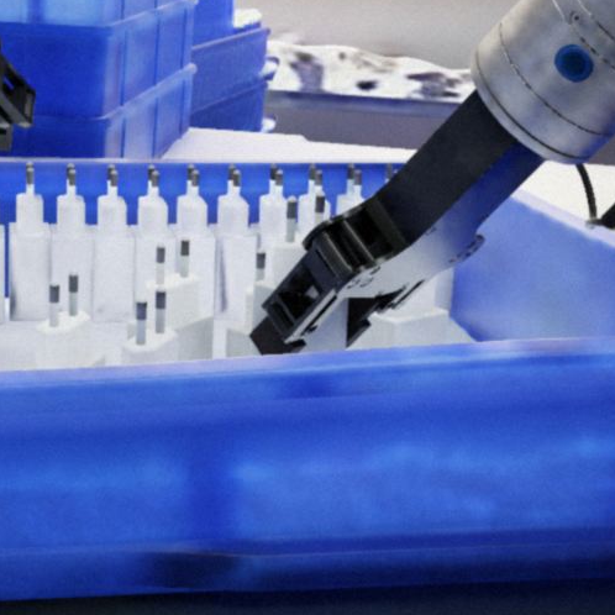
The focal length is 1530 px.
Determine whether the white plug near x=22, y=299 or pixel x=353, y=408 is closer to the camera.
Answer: Pixel x=353, y=408.
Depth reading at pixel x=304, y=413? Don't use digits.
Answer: Fifty-three centimetres.
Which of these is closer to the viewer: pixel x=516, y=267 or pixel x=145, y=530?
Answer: Pixel x=145, y=530.
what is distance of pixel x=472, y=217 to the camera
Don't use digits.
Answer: Fifty-eight centimetres.
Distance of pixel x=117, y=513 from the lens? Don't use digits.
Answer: Fifty-two centimetres.
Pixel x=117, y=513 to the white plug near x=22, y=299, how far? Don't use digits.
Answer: Thirty-four centimetres.
